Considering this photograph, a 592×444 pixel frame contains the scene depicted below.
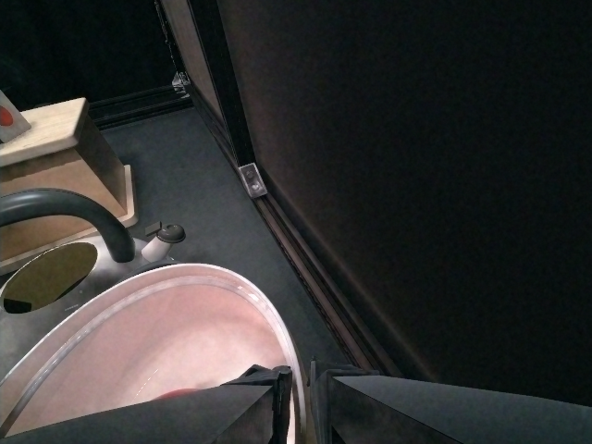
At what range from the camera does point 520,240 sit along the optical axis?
0.196 ft

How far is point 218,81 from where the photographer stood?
218 millimetres

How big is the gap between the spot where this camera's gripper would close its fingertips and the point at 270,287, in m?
0.134

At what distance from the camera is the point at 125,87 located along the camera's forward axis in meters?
0.666

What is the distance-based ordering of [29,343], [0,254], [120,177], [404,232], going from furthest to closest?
[120,177], [0,254], [29,343], [404,232]

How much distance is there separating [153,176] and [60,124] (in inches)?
5.16

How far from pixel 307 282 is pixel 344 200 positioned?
8.4 centimetres

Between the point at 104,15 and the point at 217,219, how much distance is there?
25.97 inches

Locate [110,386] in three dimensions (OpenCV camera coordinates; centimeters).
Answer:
(-9.3, 8.2, 12.1)

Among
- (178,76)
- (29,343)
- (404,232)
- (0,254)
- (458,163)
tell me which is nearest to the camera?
(458,163)

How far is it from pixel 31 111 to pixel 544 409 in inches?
18.10

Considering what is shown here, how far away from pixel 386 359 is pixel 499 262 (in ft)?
0.354

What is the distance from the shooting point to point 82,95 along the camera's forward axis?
642 mm

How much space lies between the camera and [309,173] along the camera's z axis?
0.165 metres

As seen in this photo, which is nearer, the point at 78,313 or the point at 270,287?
the point at 78,313

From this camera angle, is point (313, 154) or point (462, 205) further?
point (313, 154)

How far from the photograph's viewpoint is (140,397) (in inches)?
5.08

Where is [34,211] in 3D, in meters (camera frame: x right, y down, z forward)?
(-0.134, -0.005, 0.125)

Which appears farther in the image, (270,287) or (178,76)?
(178,76)

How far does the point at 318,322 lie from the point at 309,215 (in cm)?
8.3

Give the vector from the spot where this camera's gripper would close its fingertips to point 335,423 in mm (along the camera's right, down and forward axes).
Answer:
(7, -8, -31)

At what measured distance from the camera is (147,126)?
527mm

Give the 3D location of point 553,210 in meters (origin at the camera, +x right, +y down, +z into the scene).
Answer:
(0.055, -0.002, 0.052)

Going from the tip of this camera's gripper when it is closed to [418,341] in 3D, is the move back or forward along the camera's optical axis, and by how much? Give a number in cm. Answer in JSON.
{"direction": "forward", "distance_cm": 4.1}

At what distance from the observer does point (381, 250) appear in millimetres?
120

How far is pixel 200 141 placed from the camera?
44.2 centimetres

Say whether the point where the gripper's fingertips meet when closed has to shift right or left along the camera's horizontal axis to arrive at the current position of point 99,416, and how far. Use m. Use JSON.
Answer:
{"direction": "left", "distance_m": 0.025}
